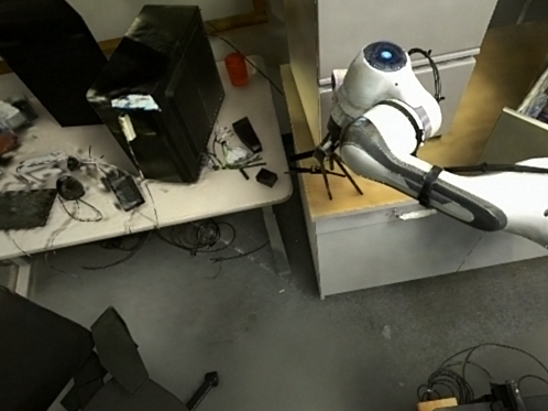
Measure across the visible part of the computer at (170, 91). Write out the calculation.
True size ~ 43.5 cm
Edge pixels: (120, 41), (211, 133)
Size in the image = sqrt((211 - 120)**2 + (133 - 41)**2) = 129 px
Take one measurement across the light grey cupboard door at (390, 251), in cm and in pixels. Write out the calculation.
True size ~ 60.7 cm
Edge pixels: (318, 265), (481, 235)
Size in the image = sqrt((481 - 318)**2 + (265 - 235)**2) = 166 px
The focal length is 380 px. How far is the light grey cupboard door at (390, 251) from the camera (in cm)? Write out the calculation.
Distance = focal length * true size / size in the image = 380 * 60.7 / 166 = 139.0 cm
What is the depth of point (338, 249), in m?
1.308
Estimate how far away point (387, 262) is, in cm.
148.0
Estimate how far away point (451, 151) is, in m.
1.136
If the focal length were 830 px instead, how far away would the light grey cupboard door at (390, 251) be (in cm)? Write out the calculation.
Distance = focal length * true size / size in the image = 830 * 60.7 / 166 = 303.5 cm
